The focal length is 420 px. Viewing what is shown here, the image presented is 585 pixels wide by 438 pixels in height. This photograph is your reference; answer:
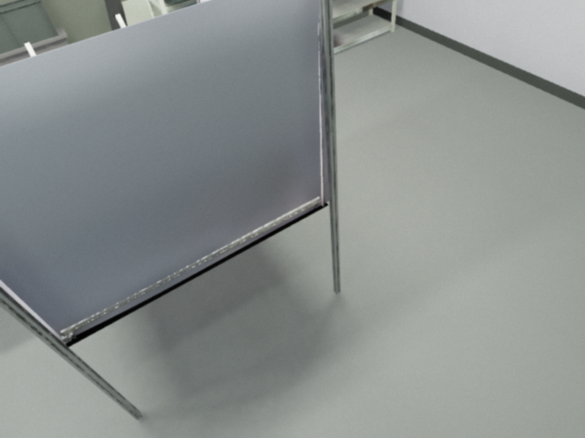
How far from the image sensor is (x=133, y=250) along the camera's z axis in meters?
1.522

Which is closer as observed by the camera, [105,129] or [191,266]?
[105,129]

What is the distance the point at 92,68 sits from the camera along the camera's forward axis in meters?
1.080

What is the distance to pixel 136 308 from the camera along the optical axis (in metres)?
1.683

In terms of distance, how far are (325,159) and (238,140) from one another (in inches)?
17.69

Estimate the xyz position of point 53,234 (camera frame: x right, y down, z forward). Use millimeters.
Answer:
(-749, 50, 1314)

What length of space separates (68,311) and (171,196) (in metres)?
0.583

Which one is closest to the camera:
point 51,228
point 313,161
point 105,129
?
point 105,129

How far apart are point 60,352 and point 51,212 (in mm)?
572

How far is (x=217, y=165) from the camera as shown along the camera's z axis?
1488 millimetres

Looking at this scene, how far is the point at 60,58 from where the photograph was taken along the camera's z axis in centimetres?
102.8

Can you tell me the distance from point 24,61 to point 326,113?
93.5cm

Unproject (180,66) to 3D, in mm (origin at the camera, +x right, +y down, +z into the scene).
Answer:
(-320, -435, 1196)

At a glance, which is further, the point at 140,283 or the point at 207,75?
the point at 140,283

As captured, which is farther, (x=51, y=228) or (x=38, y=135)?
(x=51, y=228)

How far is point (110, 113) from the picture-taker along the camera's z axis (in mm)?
1175

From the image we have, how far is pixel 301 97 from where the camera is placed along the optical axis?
1.495 metres

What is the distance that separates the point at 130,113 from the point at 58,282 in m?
0.657

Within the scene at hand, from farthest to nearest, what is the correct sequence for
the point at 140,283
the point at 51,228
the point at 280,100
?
the point at 140,283 → the point at 280,100 → the point at 51,228

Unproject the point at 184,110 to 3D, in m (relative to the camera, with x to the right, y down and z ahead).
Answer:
(-0.330, -0.333, 1.289)

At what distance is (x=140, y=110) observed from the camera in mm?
1215

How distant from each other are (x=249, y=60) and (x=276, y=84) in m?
0.140

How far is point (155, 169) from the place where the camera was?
136.4 centimetres
